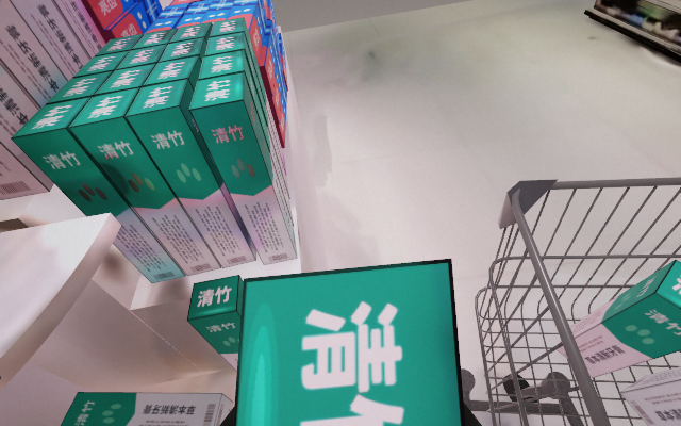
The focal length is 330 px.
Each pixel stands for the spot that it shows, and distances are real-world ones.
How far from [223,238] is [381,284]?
35.1cm

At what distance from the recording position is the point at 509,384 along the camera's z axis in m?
0.924

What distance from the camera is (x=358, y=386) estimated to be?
0.223ft

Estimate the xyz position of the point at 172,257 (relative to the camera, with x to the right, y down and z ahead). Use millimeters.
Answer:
(-199, 53, 399)

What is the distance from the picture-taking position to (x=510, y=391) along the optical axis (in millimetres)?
932

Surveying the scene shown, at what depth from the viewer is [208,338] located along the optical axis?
386 mm

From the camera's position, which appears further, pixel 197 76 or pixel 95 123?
pixel 197 76

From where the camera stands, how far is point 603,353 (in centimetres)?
40.5

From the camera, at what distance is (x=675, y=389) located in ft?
1.186

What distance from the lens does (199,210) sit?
1.167 feet

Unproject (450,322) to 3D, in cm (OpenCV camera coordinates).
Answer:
(2.3, 2.3, 7.1)

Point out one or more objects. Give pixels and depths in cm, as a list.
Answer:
- grey metal shopping cart (511, 211): 33.2 cm
- green carton (234, 64): 32.2 cm

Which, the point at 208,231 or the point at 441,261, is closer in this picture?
the point at 441,261

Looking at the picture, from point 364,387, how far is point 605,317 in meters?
0.429

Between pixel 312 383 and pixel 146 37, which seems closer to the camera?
pixel 312 383

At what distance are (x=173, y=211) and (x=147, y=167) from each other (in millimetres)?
58

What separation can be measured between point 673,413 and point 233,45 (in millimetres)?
636

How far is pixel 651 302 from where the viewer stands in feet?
1.017
